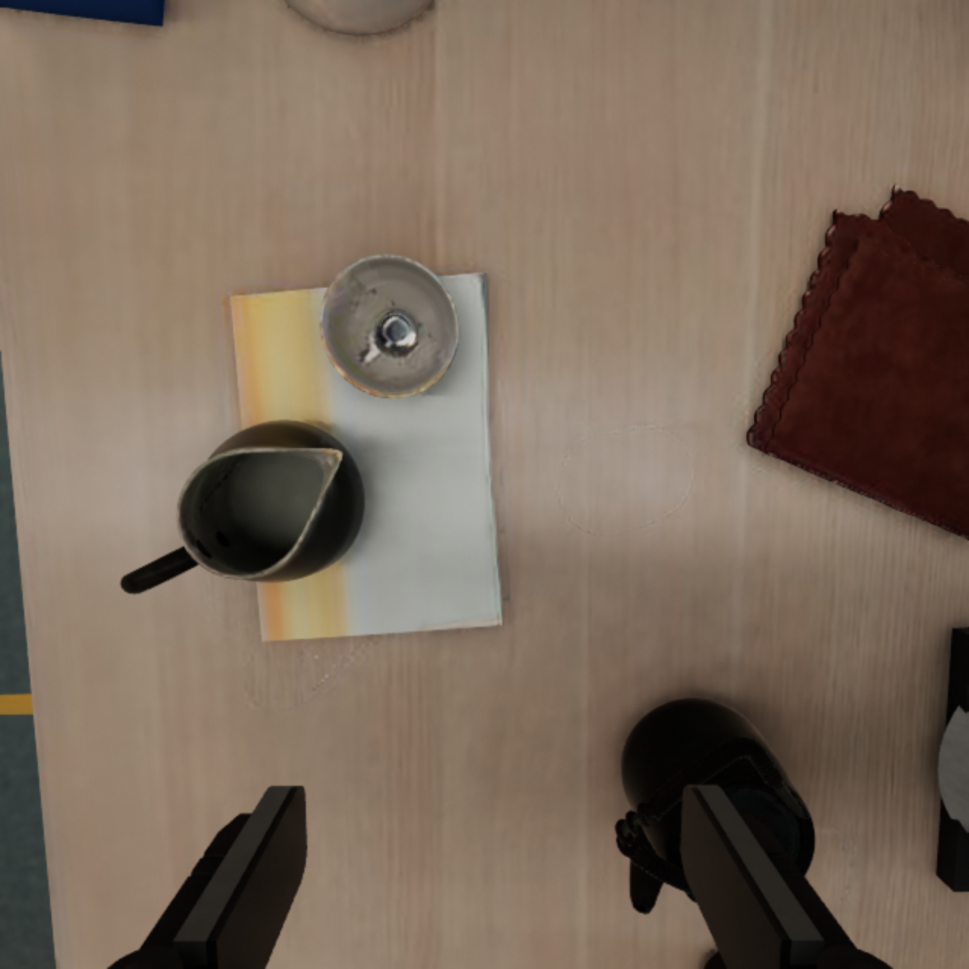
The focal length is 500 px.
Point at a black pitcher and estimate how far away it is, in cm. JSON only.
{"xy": [267, 498], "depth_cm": 30.0}
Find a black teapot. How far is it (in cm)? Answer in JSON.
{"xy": [694, 751], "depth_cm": 27.4}
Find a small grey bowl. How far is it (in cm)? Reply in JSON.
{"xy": [412, 342], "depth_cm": 28.8}
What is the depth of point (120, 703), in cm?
32.1
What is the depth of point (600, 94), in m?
0.287
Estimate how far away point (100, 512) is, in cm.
30.9
